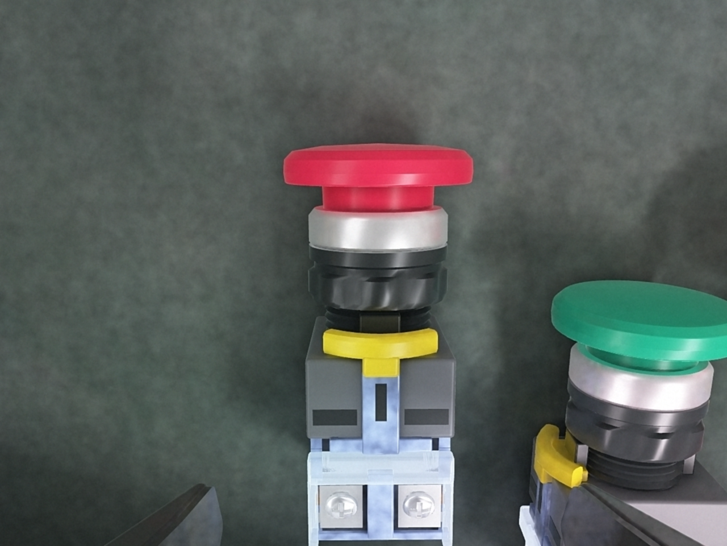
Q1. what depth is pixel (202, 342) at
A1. 171 millimeters.

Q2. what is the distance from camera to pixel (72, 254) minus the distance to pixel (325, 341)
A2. 35 millimeters.

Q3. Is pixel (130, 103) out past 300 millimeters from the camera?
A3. No.

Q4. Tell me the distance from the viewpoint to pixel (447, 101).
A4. 162 millimeters.

